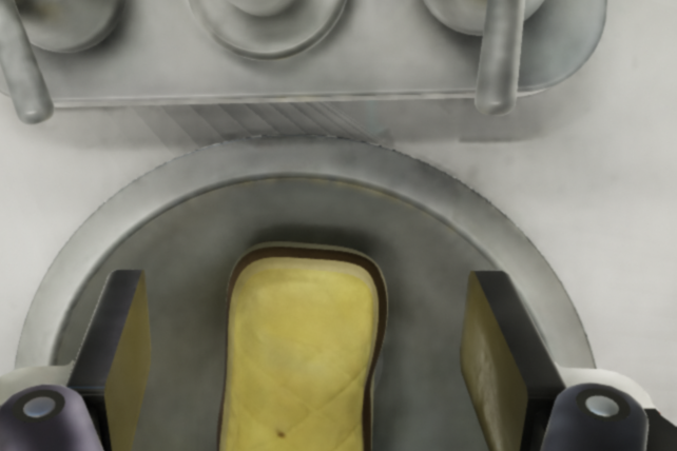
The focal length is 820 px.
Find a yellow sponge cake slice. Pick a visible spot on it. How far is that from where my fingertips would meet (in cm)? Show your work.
Where the fingertips would meet: pixel (308, 303), depth ~ 15.9 cm
Yellow sponge cake slice: pixel (313, 407), depth ~ 24.2 cm
Forward = object depth - fingertip depth = 24.2 - 15.9 = 8.3 cm
Right of the fingertips ~ 0.5 cm
Down from the fingertips ~ 3.9 cm
Total distance = sqrt(forward**2 + right**2 + down**2) = sqrt(8.3**2 + 0.5**2 + 3.9**2) = 9.2 cm
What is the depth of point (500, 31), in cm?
14.7
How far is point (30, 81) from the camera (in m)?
0.160
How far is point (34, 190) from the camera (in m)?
0.229
